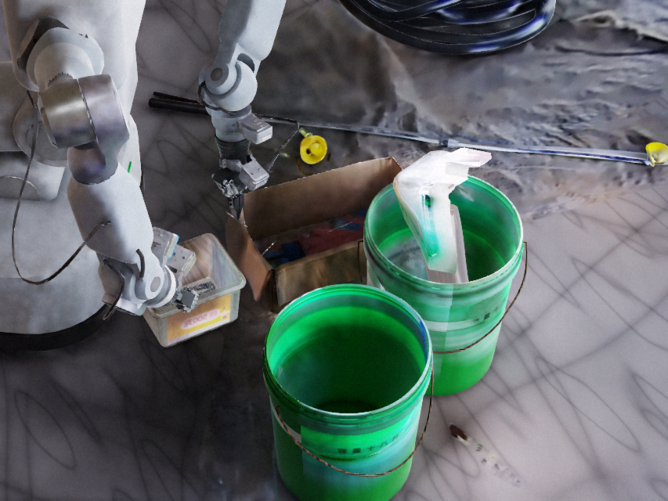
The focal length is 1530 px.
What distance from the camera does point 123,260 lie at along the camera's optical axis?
236.1 cm

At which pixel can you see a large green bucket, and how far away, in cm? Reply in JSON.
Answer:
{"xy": [375, 357], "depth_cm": 282.8}

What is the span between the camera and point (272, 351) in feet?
8.78

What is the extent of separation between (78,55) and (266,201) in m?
0.86

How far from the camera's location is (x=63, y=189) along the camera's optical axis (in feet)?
9.66

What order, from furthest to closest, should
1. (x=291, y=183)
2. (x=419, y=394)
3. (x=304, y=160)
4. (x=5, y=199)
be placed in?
(x=304, y=160), (x=291, y=183), (x=5, y=199), (x=419, y=394)

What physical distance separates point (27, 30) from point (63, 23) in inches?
3.75

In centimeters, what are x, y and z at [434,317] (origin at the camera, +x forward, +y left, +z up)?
(277.7, -18.2, -12.2)

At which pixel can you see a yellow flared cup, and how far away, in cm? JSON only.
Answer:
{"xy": [310, 154], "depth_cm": 340.1}

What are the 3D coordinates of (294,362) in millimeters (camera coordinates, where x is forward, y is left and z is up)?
(2791, 73, -205)

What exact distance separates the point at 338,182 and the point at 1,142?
0.72 meters

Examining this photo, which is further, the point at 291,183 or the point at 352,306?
the point at 291,183

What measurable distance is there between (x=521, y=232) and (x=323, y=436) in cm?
55.1

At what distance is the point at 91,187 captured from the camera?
2.26 m

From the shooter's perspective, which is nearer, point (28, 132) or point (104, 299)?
point (104, 299)

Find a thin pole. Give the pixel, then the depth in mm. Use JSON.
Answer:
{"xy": [655, 150], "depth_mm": 3406}

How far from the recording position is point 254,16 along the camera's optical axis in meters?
2.81

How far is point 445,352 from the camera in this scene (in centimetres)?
284.6

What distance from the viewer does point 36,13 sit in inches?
99.33

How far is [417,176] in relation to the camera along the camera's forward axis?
9.285 ft
